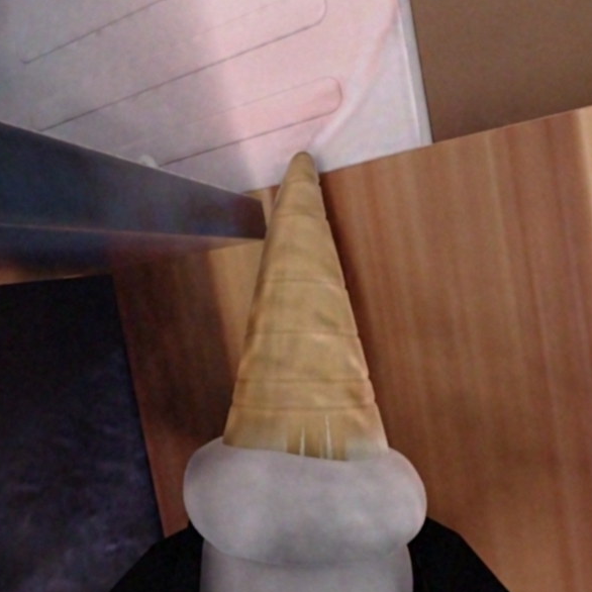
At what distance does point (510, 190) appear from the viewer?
8.7 cm

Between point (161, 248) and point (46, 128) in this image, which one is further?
point (46, 128)

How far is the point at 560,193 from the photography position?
85mm

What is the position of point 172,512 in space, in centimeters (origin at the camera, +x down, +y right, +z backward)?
(5.8, -3.3, -12.2)

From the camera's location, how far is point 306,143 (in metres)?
0.099

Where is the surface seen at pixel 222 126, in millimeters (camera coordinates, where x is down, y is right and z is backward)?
(-38, -17, -104)

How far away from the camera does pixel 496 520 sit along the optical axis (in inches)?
3.75

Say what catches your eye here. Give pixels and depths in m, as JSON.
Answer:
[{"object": "white ice cream cone", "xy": [294, 432], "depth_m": 0.068}]

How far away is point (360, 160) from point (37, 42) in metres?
0.092

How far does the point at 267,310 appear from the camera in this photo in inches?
3.06

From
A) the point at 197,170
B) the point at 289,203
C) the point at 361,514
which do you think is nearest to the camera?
the point at 361,514

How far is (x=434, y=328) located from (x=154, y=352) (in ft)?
0.229

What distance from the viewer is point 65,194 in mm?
51

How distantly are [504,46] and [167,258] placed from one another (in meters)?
0.149

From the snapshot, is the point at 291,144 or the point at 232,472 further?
the point at 291,144

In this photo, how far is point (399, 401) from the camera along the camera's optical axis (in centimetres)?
9.9

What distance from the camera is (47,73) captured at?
4.70 inches
